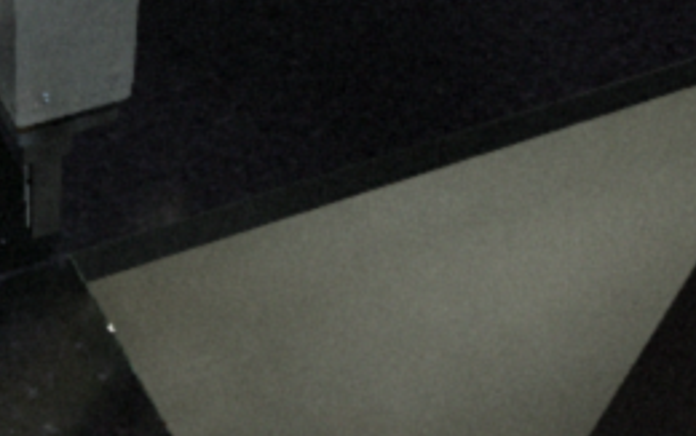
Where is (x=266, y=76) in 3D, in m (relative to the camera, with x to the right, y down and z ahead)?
(-0.053, -0.091, 0.832)

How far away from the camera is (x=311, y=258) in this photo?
99.5 centimetres

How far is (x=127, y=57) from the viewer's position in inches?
16.84

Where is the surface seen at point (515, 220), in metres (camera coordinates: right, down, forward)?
(0.139, 0.003, 1.127)

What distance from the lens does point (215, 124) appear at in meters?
0.795

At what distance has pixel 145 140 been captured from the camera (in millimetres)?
774

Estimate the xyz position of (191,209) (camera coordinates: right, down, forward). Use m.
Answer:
(-0.090, -0.005, 0.744)

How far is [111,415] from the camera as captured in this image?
641 mm

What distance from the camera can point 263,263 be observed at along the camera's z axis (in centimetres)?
96.3

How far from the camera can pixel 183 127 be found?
788 mm

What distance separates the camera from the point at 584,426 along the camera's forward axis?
5.321 feet

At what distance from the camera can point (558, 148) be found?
42.27 inches
